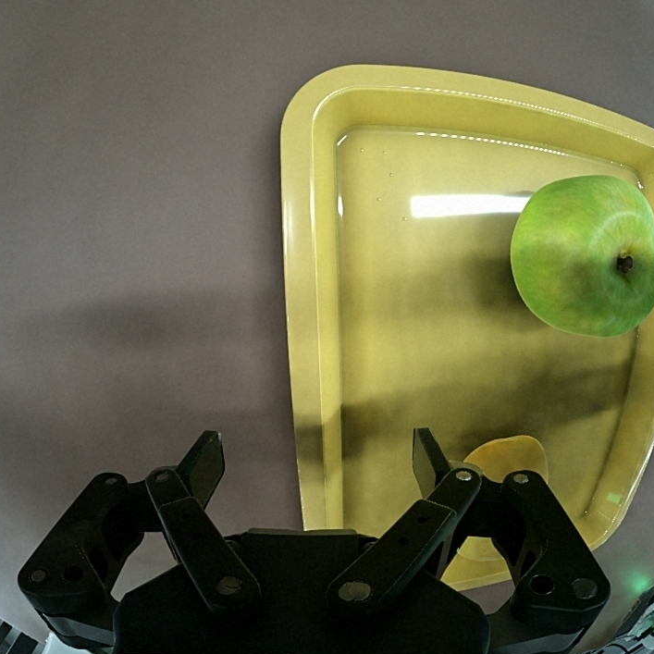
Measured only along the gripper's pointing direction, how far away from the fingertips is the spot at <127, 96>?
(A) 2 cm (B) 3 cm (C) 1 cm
B
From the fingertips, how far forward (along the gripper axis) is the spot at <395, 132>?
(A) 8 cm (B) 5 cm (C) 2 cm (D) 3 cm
D
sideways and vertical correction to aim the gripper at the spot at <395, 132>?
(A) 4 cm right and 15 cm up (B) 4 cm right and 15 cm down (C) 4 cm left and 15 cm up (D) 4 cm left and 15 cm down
A
